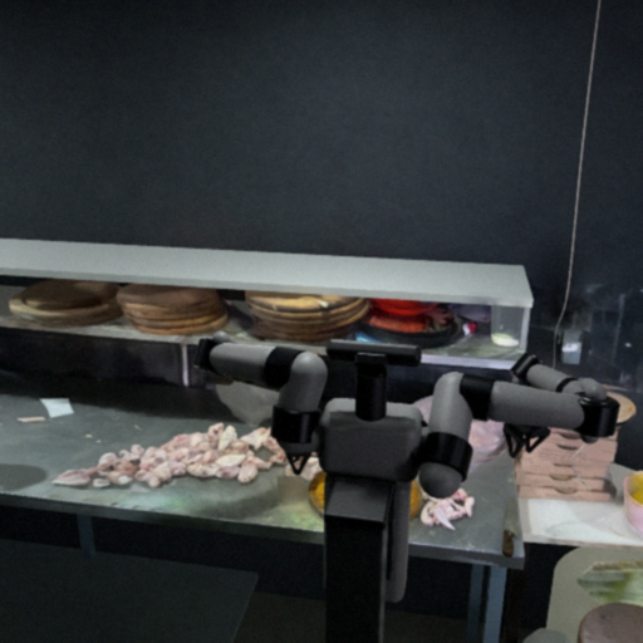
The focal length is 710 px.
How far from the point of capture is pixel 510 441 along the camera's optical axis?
5.730ft

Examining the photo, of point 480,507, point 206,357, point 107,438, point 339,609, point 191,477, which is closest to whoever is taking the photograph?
point 339,609

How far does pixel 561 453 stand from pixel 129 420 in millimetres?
1329

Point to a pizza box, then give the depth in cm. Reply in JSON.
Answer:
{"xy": [572, 451], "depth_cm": 204.3}

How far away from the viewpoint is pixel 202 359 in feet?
4.978

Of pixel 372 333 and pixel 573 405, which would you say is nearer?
pixel 573 405

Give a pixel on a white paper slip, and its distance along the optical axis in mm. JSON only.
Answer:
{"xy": [59, 410], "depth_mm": 2320}

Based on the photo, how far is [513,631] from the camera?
214.1 centimetres

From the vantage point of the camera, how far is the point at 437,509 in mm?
1772

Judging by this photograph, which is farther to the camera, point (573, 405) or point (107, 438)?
point (107, 438)

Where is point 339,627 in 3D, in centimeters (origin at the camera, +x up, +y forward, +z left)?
(-57.3, 132.5, -3.4)

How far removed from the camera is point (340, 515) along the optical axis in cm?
124.0

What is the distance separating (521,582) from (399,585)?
2.634 ft

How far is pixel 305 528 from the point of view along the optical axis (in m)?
1.743

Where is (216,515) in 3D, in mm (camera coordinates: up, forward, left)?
(-491, 1789, 265)

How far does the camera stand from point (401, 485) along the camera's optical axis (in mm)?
1363

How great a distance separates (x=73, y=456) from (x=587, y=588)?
1518mm

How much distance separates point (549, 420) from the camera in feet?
4.390

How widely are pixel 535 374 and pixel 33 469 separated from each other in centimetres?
138.5
